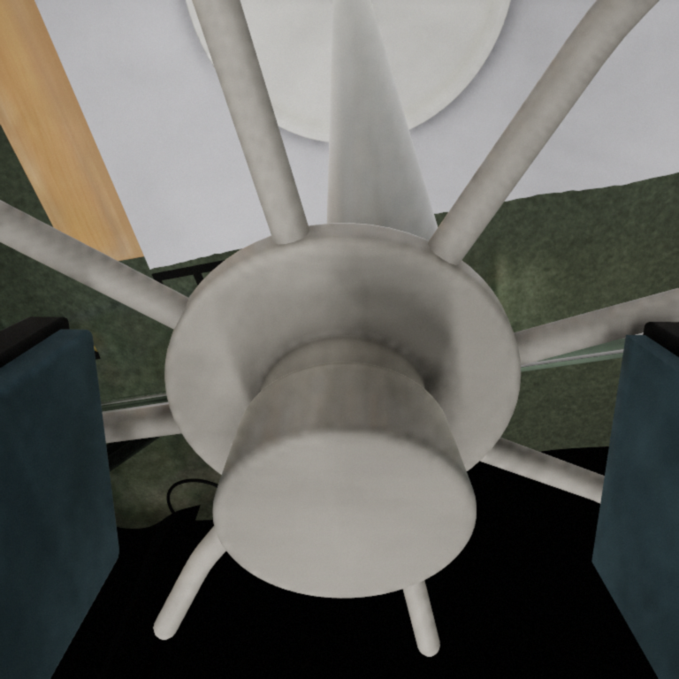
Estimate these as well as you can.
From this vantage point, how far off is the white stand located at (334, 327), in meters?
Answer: 0.067 m
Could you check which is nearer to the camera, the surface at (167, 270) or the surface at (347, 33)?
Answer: the surface at (347, 33)
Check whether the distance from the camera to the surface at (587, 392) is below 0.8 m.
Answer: no
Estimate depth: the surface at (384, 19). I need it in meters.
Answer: 0.406 m
